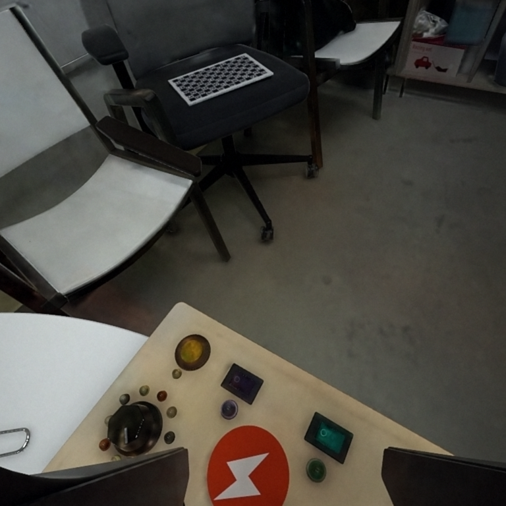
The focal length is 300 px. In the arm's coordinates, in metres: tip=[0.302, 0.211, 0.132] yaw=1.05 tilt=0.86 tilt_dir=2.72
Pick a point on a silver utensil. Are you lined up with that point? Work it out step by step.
Silver utensil: pixel (15, 452)
Going straight down, the gripper lands at: (289, 463)
Error right in the picture: about -0.175 m
Error up in the picture: about 0.006 m
Picture right, in the arm's axes = (cos(yaw), sin(yaw)) = (cos(1.05), sin(1.05)) = (0.498, 0.867)
Picture up, in the arm's axes = (-sin(yaw), cos(yaw)) = (-0.867, 0.498)
Move = error right * picture right + error up * picture up = -0.175 * (0.498, 0.867) + 0.006 * (-0.867, 0.498) = (-0.092, -0.149) m
Target = tip + move = (0.302, 0.211) + (-0.092, -0.149) = (0.210, 0.062) m
Distance to move = sqrt((-0.092)^2 + (-0.149)^2) = 0.175 m
Lined up (within 0.02 m)? 0.175 >= 0.02, so no
